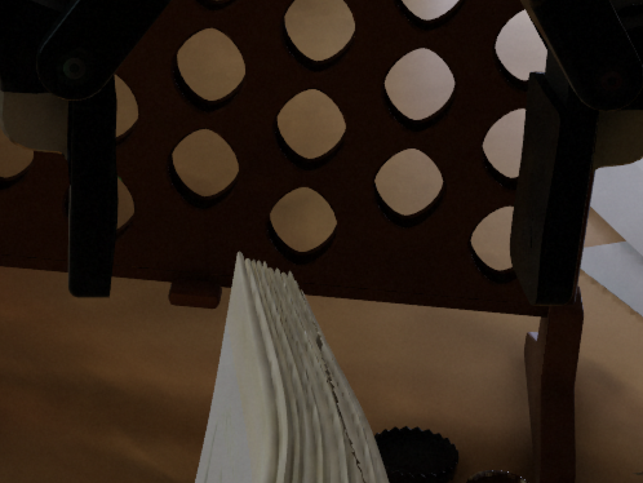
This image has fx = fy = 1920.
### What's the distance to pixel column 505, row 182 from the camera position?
66 cm

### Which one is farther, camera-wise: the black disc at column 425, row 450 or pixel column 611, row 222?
pixel column 611, row 222

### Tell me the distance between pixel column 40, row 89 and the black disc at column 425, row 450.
37 cm

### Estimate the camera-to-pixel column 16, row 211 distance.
66 cm

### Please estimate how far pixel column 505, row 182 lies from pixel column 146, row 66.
13 cm

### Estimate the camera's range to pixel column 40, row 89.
31 cm

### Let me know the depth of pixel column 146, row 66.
64 cm

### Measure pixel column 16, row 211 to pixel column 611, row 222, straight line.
30 cm

